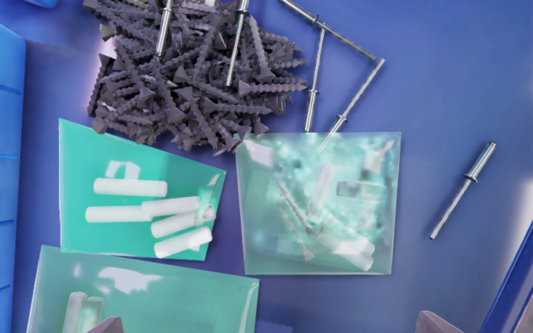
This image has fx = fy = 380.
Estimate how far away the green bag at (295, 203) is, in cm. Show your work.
Real size ≈ 6.3 cm
Edges: (239, 203), (396, 203)
Size in pixels = 396 - 239 = 157 px
Depth = focal length · real size / size in pixels = 380 · 6.3 / 157 = 15.2 cm
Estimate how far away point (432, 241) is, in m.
0.162
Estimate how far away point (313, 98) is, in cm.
15.9
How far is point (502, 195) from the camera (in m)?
0.162
